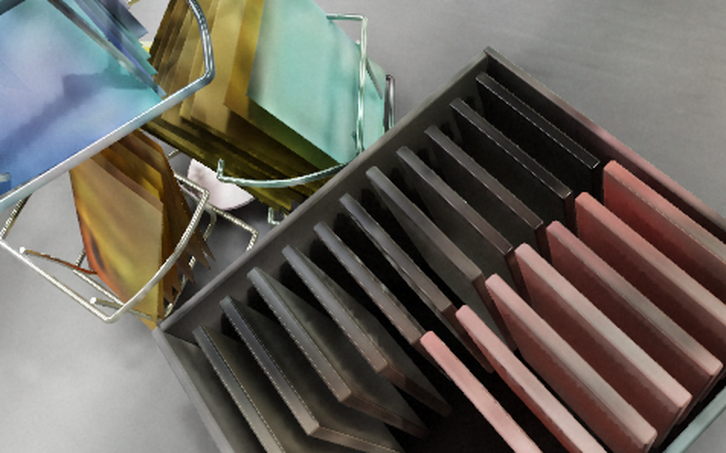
Based on this photo, what's the distance between the spot at pixel (x=322, y=200) and the pink tea sachets at (x=632, y=290)?
Roughly 9.1 cm
Estimate depth: the dark tea sachets at (x=299, y=386).
Roughly 17.7 cm
quick q: the spot at pixel (x=322, y=200) under 8 cm from the cam?
No
Quick one: depth of the pink tea sachets at (x=632, y=290)?
Roughly 14.7 cm
How far apart, point to point, are the yellow-orange tea sachets at (x=118, y=260) and the dark tea sachets at (x=299, y=386)?
Roughly 12.8 cm
Can you tell how far the spot at pixel (x=681, y=371) is from the camera?
Roughly 15.2 cm
Which of these two is further from the camera: the spot at pixel (x=600, y=54), the spot at pixel (x=720, y=205)?
The spot at pixel (x=600, y=54)
How much distance separates the camera from the yellow-orange tea sachets at (x=118, y=260)?
Roughly 27.3 cm
